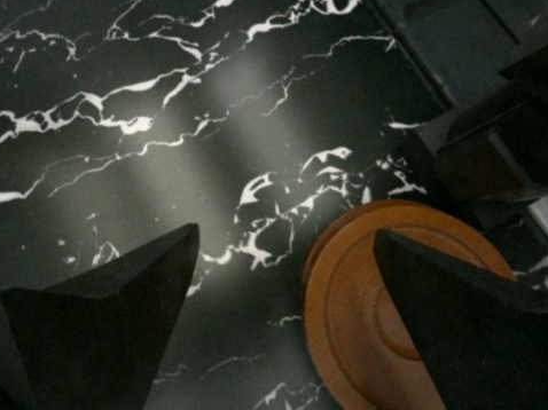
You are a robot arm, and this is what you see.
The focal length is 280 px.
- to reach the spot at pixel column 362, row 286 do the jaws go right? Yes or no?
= Yes.
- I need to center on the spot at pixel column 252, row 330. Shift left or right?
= left
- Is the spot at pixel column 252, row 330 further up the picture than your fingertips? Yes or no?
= No.
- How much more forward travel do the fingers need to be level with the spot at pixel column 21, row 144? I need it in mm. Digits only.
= 81
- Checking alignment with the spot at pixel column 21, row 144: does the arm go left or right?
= left
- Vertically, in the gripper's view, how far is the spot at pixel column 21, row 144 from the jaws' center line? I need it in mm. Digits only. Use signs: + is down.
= -21
